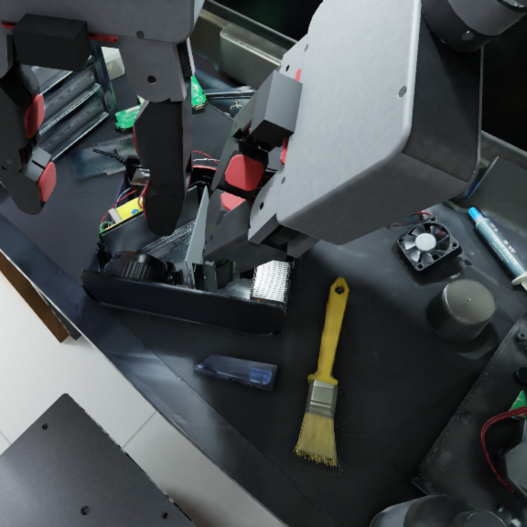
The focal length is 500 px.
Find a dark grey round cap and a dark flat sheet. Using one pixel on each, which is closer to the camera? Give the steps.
Dark grey round cap: pixel (462, 311), depth ≈ 46.3 cm
Dark flat sheet: pixel (84, 158), depth ≈ 64.2 cm
Compare the depths: 46.3 < 64.2
Answer: dark grey round cap
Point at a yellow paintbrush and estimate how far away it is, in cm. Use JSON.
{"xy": [314, 444], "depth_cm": 43.7}
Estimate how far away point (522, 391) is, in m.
0.454
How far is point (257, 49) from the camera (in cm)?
63.2
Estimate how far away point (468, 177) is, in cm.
22.9
